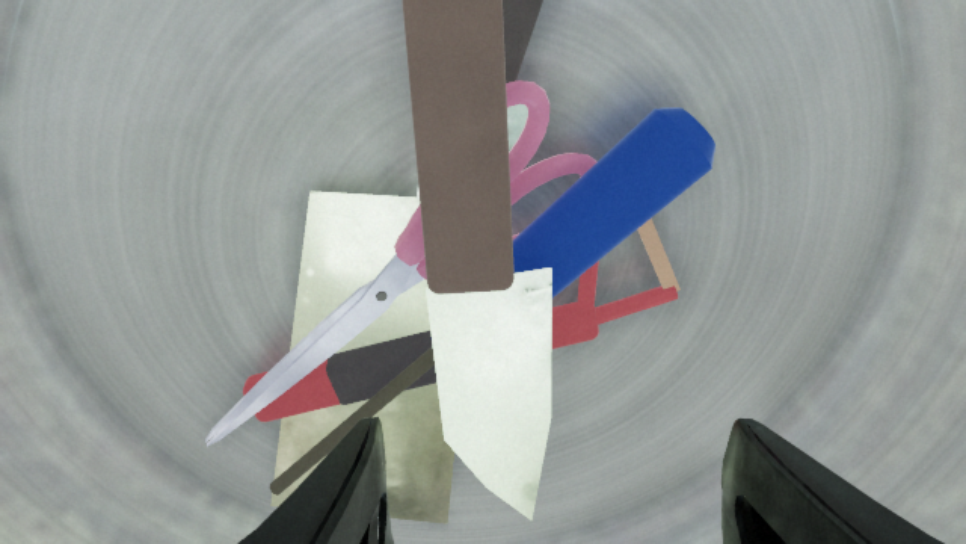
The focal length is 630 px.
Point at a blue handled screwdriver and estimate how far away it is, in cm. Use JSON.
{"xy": [587, 230], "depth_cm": 21.1}
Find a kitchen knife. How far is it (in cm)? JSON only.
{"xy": [471, 183], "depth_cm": 18.7}
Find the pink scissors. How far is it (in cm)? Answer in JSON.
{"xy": [409, 274], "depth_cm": 23.1}
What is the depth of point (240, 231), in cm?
23.6
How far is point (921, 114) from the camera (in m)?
0.233
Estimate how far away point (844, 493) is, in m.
0.081
